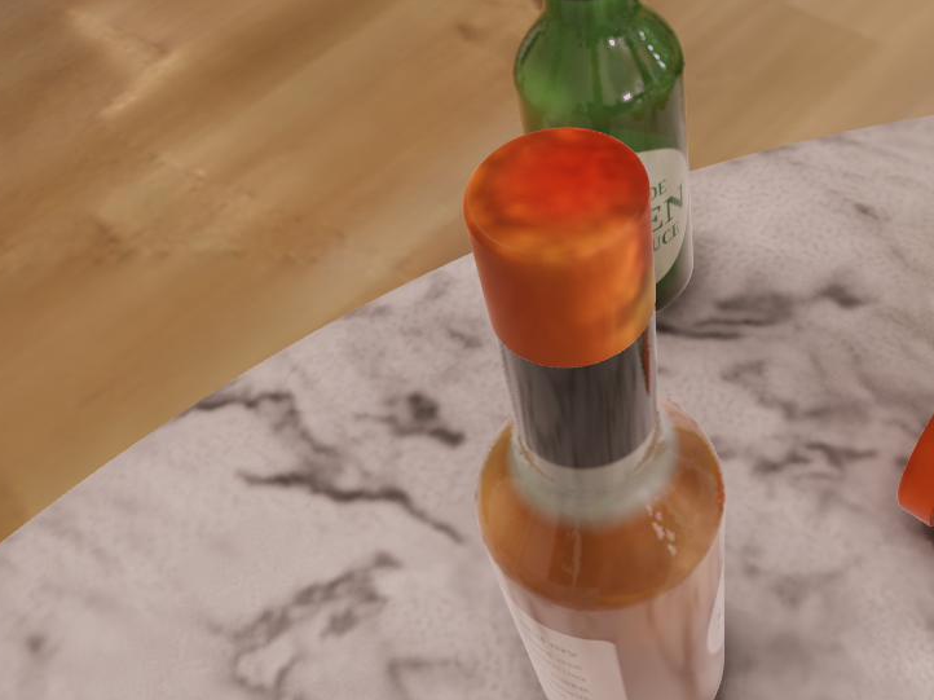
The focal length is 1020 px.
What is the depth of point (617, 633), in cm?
19.4
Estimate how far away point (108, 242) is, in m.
1.495
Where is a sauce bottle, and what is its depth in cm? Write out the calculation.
Pixel: (648, 481)
Opposite edges: (485, 547), (724, 518)
Span in pixels = √((724 − 485)² + (547 − 518)²) = 241 px
Real span ≈ 4.5 cm
Distance = focal length × real span ÷ span in pixels = 1020 × 4.5 ÷ 241 = 19.0 cm
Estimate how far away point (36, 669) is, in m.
0.294
